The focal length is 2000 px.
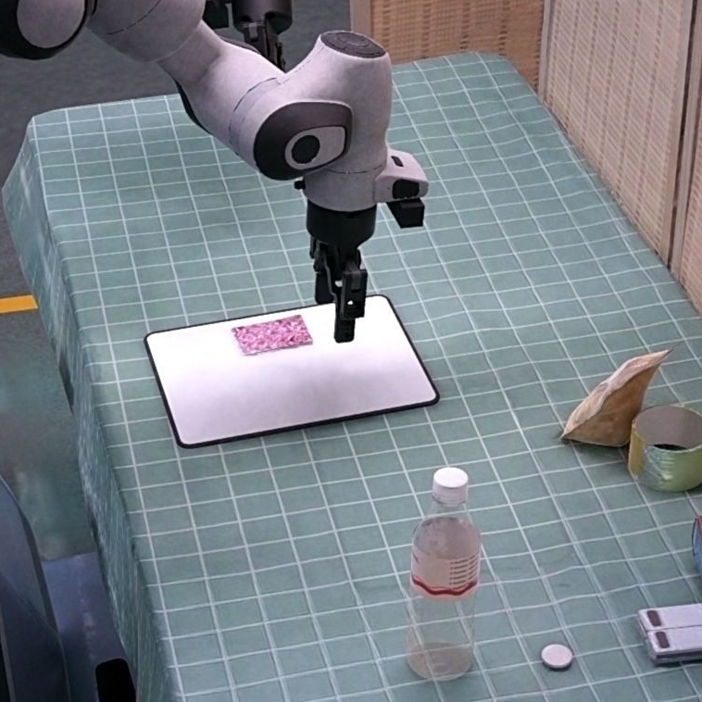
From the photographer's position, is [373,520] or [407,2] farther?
[407,2]

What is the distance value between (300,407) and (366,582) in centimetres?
29.6

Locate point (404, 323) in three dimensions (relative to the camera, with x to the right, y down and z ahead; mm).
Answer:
(63, -32, 2382)

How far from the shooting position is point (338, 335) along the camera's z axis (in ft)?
7.17

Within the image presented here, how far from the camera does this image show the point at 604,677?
189.9 centimetres

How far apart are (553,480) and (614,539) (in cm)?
11.1

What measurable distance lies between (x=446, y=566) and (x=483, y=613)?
0.581 ft

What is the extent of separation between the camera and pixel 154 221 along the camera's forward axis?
2.58m

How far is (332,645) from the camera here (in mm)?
1941

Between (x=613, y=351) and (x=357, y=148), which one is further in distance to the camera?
(x=613, y=351)

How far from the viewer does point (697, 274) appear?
7.835 feet

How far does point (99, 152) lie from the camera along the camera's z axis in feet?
8.93

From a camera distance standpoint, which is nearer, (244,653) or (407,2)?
(244,653)

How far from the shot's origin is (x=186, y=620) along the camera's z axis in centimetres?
197.2

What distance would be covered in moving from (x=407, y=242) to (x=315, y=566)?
61.5 cm

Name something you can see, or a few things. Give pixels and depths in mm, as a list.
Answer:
- green tape roll (675, 420): 2161 mm
- clear plastic bottle (440, 656): 1874 mm
- round grey lid (562, 658): 1910 mm

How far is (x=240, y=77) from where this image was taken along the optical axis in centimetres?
202.9

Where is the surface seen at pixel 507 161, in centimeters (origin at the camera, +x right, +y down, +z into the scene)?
(21.0, -25.3, 267.6)
